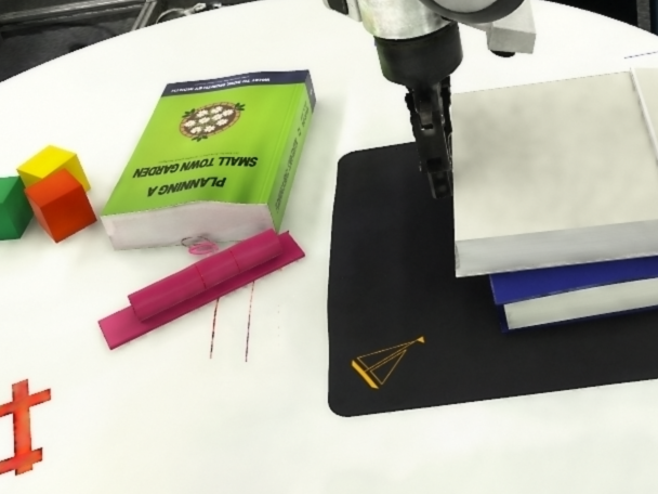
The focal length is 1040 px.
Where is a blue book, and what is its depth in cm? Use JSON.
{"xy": [623, 294], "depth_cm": 84.1}
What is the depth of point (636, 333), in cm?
83.2
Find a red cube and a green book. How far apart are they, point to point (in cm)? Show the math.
Red cube: at (66, 217), depth ≈ 110.0 cm
Green book: at (210, 186), depth ≈ 103.6 cm
Difference in the image plane ≈ 16.4 cm
Depth difference = 110.0 - 103.6 = 6.4 cm
Straight-line distance = √(difference in the image plane² + depth difference²) = √(16.4² + 6.4²) = 17.6 cm
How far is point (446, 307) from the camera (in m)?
0.901
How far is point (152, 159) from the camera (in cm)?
111.7
